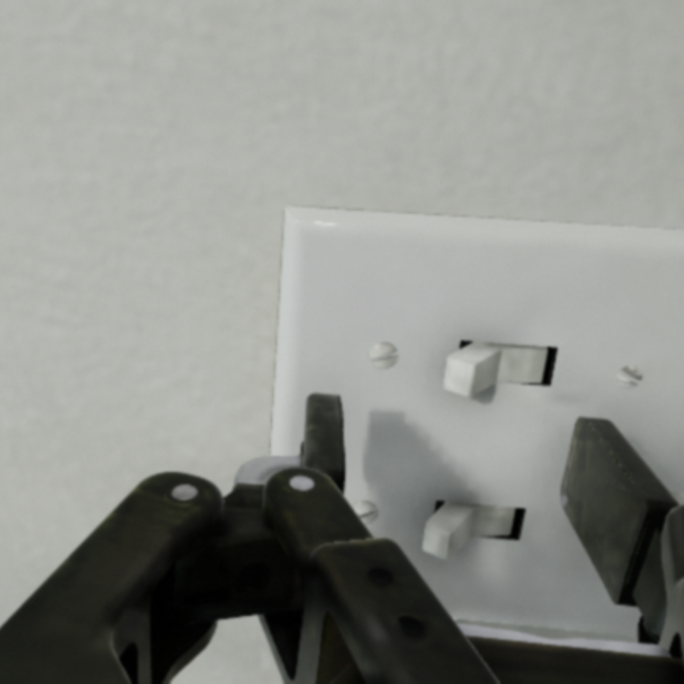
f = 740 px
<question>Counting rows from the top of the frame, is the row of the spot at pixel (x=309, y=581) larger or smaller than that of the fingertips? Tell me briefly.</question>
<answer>The row number is larger for the spot at pixel (x=309, y=581).</answer>
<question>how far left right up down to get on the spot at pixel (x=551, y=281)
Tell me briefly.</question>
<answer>I'd say 2.5 cm to the right and 3.1 cm up.</answer>
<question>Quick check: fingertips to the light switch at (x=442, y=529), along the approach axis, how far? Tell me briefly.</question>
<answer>Roughly 1.0 cm ahead of the tips.</answer>
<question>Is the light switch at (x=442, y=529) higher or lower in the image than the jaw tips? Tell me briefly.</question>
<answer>In the image, the light switch at (x=442, y=529) appears lower than the jaw tips.</answer>
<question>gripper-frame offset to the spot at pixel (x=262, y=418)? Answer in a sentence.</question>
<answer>Move the gripper 4.5 cm to the left, 1.0 cm down and 2.7 cm forward.</answer>
